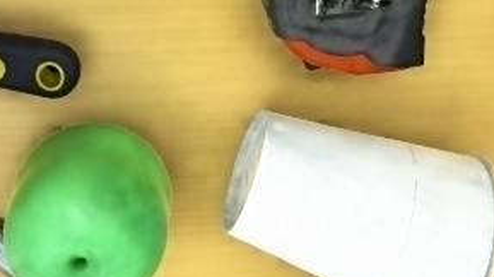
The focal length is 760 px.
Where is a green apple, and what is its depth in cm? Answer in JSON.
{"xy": [62, 224], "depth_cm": 32.5}
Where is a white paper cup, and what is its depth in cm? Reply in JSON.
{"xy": [351, 197], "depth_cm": 32.9}
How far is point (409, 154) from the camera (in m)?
0.348
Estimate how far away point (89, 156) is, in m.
0.342
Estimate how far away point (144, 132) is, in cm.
38.3
